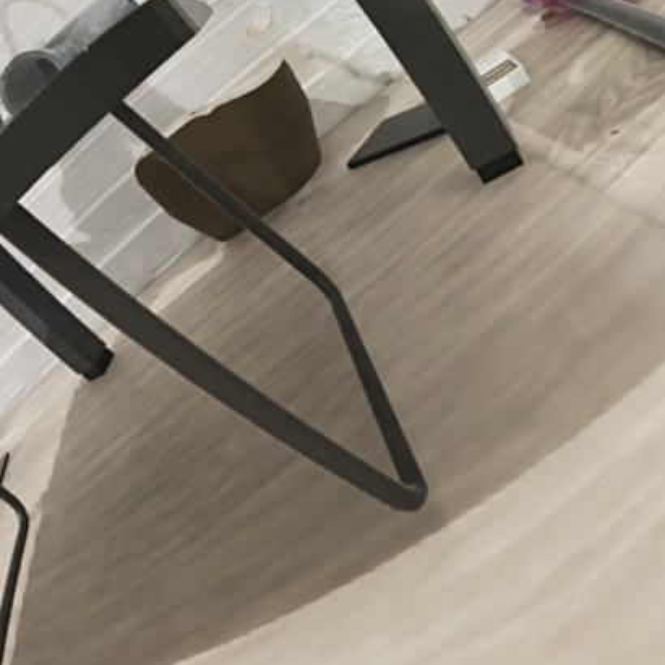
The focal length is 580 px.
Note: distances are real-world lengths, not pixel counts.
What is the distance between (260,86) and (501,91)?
254 millimetres

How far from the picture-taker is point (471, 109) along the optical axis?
40.2 centimetres

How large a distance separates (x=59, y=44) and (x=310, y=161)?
524 mm

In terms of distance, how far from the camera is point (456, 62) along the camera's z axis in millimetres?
376

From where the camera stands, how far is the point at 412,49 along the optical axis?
1.227ft

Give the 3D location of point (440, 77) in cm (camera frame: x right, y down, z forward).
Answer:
(8.0, -18.4, 38.6)

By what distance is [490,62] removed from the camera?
21.62 inches

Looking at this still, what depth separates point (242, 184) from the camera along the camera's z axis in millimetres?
656

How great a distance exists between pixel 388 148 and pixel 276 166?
0.449 ft

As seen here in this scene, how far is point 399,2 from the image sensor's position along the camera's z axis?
0.35 m

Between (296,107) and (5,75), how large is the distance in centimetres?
50.8

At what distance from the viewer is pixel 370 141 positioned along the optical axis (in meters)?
0.64

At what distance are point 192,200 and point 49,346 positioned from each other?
273mm

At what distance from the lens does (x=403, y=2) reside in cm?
34.9

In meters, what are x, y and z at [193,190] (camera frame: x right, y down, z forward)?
(-0.163, -0.162, 0.645)

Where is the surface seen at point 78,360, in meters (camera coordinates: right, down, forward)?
(-0.328, 0.046, 0.704)

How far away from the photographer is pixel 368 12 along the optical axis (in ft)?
1.17

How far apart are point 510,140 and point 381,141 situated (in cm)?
22.7
